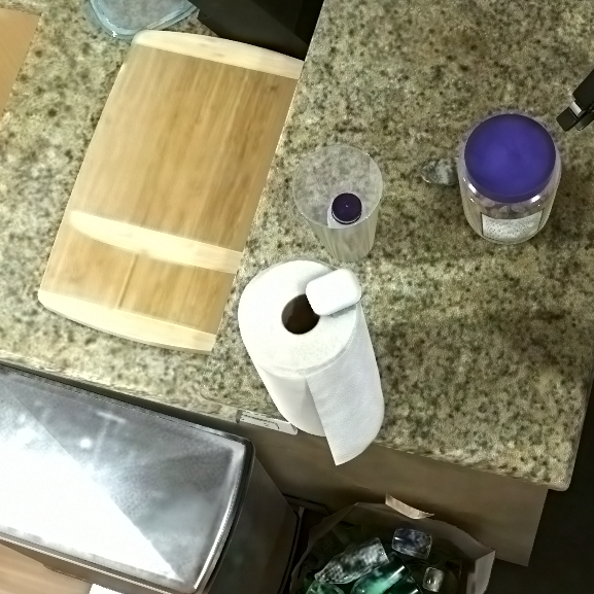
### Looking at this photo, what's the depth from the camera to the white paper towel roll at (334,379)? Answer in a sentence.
The white paper towel roll at (334,379) has a depth from the camera of 1.59 metres.

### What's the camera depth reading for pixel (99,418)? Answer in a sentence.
The photo places pixel (99,418) at a depth of 2.19 metres.

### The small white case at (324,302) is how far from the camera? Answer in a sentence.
The range from the camera to the small white case at (324,302) is 1.56 metres.

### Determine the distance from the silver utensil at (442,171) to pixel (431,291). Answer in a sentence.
The silver utensil at (442,171) and pixel (431,291) are 0.17 metres apart.

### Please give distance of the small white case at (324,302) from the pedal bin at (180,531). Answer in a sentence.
The vector from the small white case at (324,302) to the pedal bin at (180,531) has a length of 0.69 metres.

